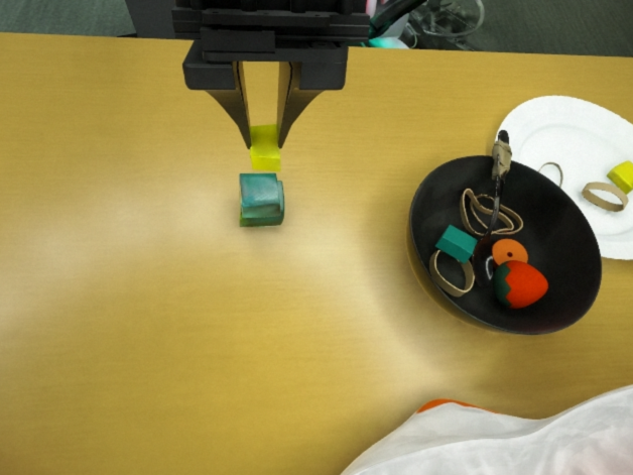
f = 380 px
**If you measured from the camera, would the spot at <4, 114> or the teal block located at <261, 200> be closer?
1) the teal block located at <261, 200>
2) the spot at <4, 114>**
1) the teal block located at <261, 200>

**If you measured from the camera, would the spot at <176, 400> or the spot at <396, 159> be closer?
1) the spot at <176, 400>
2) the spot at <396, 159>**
1) the spot at <176, 400>

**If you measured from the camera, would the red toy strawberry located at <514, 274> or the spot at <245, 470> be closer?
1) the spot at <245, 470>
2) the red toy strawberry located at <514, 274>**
1) the spot at <245, 470>

